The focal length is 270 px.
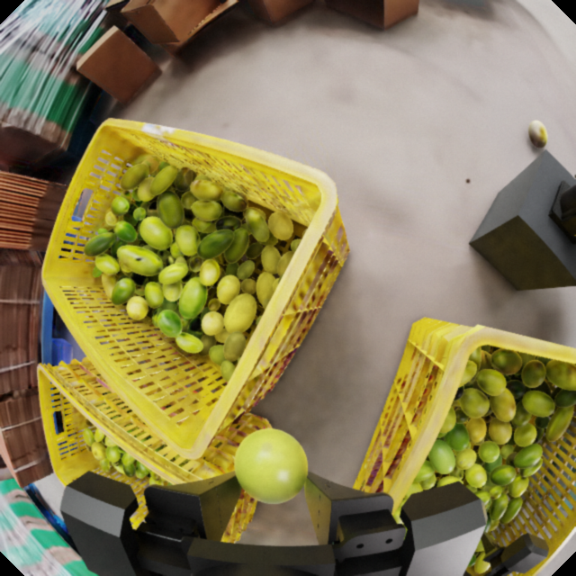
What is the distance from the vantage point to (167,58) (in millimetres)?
677

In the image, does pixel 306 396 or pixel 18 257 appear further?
pixel 18 257

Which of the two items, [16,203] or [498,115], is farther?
[16,203]

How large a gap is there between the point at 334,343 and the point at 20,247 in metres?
0.860

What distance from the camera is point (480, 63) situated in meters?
0.397

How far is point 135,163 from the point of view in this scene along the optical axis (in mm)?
472

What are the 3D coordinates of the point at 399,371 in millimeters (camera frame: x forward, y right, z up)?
(433, 197, -147)

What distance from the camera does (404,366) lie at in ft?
1.315

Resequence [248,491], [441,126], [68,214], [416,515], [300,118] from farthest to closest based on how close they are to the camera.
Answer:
1. [300,118]
2. [441,126]
3. [68,214]
4. [248,491]
5. [416,515]

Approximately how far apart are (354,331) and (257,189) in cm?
29.4

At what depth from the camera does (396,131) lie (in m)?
0.462

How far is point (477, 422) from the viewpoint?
13.60 inches

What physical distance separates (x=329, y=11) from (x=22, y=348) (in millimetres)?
1421

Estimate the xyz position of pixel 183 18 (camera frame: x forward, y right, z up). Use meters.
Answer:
(0.517, -0.347, 0.892)

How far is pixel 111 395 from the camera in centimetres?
40.8

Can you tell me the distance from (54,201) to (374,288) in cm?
89.3

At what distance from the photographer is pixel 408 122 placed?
45.5 centimetres
